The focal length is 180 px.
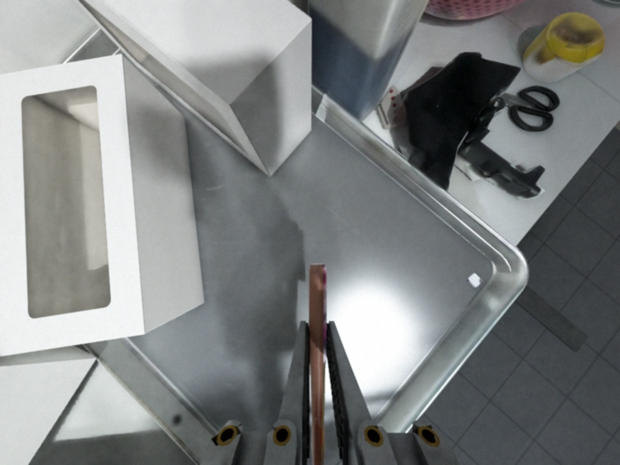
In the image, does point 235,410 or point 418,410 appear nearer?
point 418,410

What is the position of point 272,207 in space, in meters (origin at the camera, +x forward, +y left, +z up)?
(0.234, 0.049, 0.033)

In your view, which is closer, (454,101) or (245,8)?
(245,8)

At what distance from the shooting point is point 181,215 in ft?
0.691

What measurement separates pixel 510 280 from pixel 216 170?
0.386 metres

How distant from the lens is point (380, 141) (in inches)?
8.54

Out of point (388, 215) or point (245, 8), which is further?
point (388, 215)

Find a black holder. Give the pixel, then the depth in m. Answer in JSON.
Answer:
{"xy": [430, 109], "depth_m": 0.214}

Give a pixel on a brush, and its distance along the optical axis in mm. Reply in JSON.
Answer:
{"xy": [317, 330], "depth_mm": 130}

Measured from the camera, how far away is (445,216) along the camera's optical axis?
223mm

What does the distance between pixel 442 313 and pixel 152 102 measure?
0.412m

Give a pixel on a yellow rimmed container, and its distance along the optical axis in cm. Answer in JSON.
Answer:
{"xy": [554, 53], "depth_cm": 22.5}

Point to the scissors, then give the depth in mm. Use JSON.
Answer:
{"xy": [527, 101], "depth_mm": 247}

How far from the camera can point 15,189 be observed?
0.519 ft

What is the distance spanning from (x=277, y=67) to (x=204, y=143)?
165 mm

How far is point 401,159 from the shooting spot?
215 millimetres

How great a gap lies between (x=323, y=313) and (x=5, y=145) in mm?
317

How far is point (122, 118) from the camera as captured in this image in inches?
6.34

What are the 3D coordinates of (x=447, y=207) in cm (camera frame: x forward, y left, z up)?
(21.8, -16.8, 3.0)

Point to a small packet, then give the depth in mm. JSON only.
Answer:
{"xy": [386, 108], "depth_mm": 247}

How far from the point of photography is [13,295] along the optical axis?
5.95 inches

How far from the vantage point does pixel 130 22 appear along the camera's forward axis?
12.5 cm
